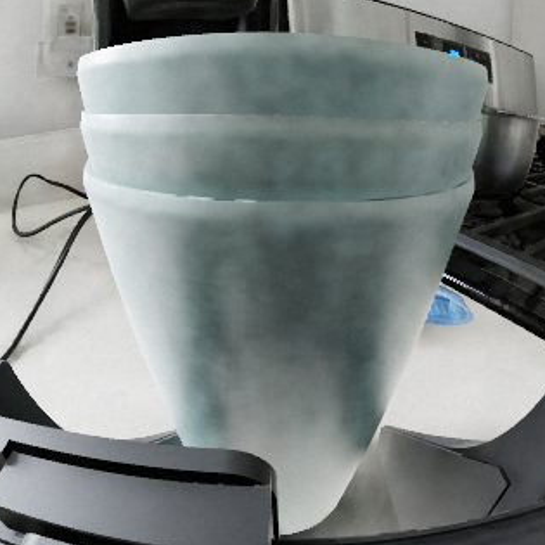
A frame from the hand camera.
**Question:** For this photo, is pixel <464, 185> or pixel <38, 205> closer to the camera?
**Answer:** It's pixel <464, 185>.

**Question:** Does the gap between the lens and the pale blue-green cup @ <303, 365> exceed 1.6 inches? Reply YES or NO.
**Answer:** YES.

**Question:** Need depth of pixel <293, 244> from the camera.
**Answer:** It's 2.1 inches away.

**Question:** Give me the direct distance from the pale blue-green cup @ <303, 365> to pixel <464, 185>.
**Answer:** Roughly 1.7 inches.

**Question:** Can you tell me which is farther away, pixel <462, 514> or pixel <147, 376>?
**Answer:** Pixel <147, 376> lies farther out.

